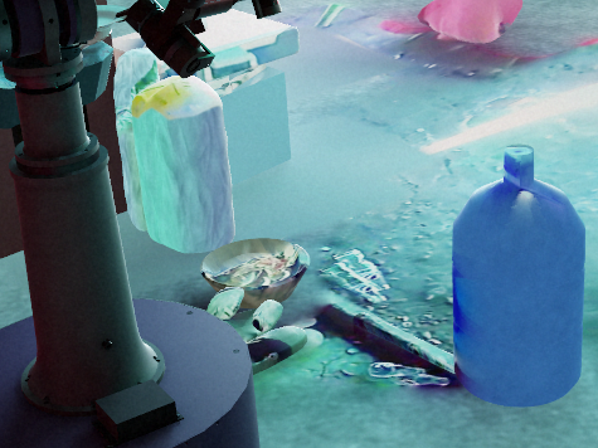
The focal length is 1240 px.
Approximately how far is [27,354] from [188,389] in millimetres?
343

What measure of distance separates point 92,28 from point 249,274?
1.203 meters

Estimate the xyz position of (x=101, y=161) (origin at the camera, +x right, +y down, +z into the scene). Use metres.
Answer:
(-0.317, -0.100, 1.978)

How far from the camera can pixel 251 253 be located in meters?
3.110

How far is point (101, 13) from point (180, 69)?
52.1 cm

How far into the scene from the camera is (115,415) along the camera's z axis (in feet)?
6.535

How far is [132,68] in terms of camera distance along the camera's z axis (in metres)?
3.328

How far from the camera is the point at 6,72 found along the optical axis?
1898 mm

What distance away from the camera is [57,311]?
203.2 cm

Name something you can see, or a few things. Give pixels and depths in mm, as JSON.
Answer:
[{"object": "plastic bag", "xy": [161, 121], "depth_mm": 3089}]

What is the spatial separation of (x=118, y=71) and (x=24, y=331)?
1174 millimetres

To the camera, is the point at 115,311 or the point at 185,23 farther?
the point at 185,23

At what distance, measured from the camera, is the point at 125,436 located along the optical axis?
198.8 cm

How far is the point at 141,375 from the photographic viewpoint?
212.6 cm

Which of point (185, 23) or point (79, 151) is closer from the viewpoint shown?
point (79, 151)

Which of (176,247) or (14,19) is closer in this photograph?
(14,19)

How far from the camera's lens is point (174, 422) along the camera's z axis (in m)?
2.033

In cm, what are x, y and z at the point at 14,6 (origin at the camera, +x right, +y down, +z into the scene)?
(-42.1, -32.1, 182.1)
